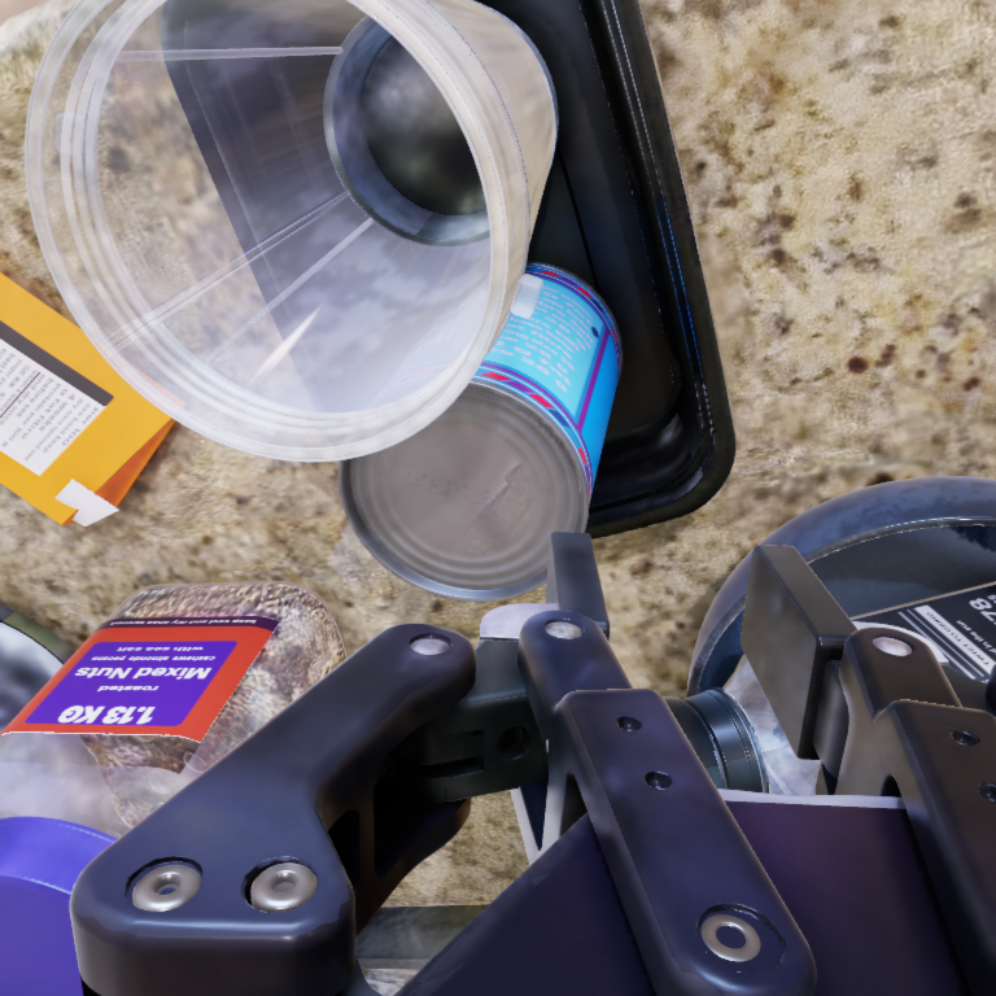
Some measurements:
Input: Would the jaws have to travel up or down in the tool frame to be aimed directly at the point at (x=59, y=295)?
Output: up
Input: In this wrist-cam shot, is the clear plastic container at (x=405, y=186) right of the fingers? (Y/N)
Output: N
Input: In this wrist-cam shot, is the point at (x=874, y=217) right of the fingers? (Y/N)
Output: Y
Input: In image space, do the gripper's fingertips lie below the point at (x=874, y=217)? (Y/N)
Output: Y
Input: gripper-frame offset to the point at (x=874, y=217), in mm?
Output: right: 92, then up: 59, then forward: 165
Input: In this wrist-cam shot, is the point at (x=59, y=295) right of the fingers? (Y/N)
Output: N
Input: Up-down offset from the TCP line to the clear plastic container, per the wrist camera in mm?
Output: up: 68
